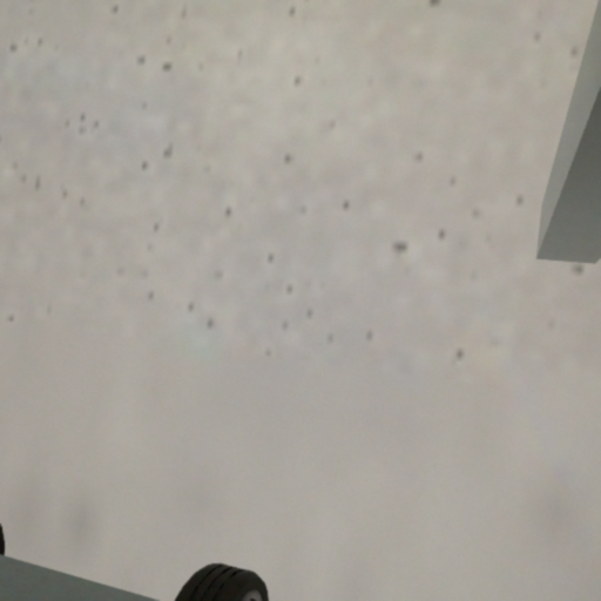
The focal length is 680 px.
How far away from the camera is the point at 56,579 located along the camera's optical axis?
473 millimetres

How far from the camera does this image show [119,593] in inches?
18.29

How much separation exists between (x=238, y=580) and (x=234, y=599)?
0.85 inches

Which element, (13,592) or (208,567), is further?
(208,567)

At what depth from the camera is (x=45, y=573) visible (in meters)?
0.48

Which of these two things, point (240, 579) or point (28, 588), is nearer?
point (28, 588)

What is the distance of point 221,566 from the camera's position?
588mm

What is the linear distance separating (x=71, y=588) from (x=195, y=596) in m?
0.11

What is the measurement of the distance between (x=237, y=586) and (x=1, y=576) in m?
0.18

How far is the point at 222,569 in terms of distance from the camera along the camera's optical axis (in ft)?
1.88

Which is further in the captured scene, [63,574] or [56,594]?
[63,574]

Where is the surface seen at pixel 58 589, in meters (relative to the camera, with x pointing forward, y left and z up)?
(0.456, 0.163, -0.195)

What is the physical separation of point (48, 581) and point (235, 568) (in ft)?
0.55

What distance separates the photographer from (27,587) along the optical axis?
453 mm

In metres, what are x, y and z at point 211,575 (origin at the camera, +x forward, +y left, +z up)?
(0.557, 0.073, -0.226)

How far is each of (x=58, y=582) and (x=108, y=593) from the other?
0.04 m

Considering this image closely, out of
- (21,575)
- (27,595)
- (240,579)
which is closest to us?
(27,595)

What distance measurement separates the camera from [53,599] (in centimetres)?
44.1

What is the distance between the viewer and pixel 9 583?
1.491 ft

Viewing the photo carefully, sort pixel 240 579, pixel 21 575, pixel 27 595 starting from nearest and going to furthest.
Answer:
pixel 27 595, pixel 21 575, pixel 240 579

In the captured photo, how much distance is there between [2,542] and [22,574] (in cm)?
28.5

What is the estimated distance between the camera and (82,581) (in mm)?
475

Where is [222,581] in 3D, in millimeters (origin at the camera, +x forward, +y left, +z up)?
(550, 63, -228)
